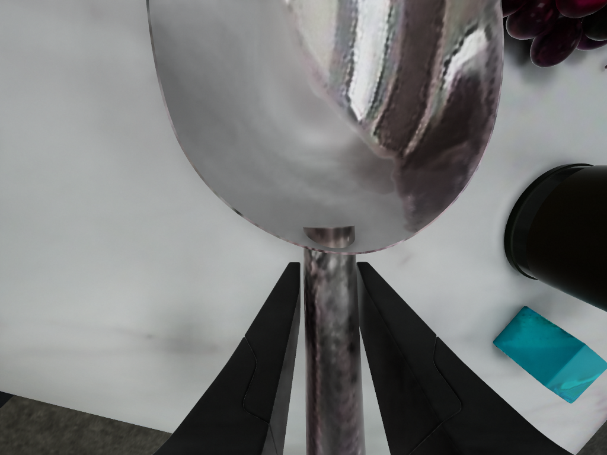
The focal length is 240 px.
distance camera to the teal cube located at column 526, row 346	17.4 cm
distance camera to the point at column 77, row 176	11.4 cm
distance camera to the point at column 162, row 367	14.8 cm
